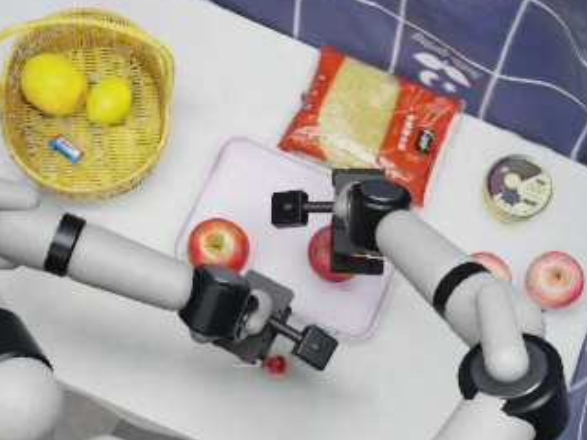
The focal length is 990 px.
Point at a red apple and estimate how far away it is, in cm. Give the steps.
Position in the image: (542, 285)
Edges: (533, 260), (574, 300)
Apparent size = sqrt((574 - 533)^2 + (300 - 260)^2) = 57 px
Physical size: about 7.7 cm
Depth = focal length * physical size / apparent size = 990 * 7.7 / 57 = 133.7 cm
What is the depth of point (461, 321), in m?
0.895
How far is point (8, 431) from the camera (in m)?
0.754
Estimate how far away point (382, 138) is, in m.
1.415
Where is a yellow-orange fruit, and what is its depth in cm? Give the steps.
Position in the image: (43, 88)
Edges: (29, 59), (78, 108)
Apparent size = sqrt((78 - 29)^2 + (108 - 59)^2) = 69 px
Physical size: about 9.1 cm
Depth = focal length * physical size / apparent size = 990 * 9.1 / 69 = 130.6 cm
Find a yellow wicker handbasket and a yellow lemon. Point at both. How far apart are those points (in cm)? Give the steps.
Yellow wicker handbasket: at (65, 44), depth: about 142.4 cm
Yellow lemon: at (99, 109), depth: about 136.2 cm
Gap across the image: about 12.1 cm
Depth gap = 142.4 - 136.2 = 6.2 cm
Straight-line distance = sqrt(gap across the image^2 + depth gap^2) = sqrt(12.1^2 + 6.2^2) = 13.6 cm
